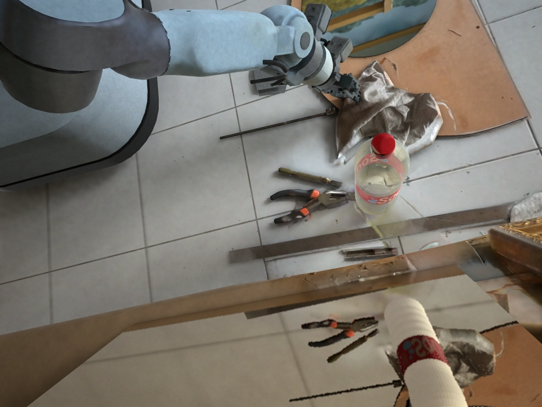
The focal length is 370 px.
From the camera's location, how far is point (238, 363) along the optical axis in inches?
19.11

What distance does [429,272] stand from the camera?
0.64 meters

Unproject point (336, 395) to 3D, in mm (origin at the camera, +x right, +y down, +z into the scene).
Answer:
(65, 191, 366)

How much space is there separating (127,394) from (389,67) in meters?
0.82

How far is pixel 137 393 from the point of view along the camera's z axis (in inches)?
18.68

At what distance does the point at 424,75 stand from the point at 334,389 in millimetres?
716

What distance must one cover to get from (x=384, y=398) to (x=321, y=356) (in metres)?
0.12

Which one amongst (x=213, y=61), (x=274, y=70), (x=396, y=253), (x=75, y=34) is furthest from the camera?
(x=396, y=253)

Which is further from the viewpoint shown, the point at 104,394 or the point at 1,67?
the point at 104,394

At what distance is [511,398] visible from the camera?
30.2 centimetres

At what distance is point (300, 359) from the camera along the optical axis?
45.3cm

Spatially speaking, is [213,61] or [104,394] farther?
[104,394]

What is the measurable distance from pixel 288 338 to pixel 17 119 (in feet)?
2.40

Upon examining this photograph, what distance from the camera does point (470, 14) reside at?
0.83 meters

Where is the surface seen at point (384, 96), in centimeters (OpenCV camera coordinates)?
(25.2, -23.9, 81.4)

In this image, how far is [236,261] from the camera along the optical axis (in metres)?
0.86

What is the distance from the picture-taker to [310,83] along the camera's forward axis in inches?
27.16
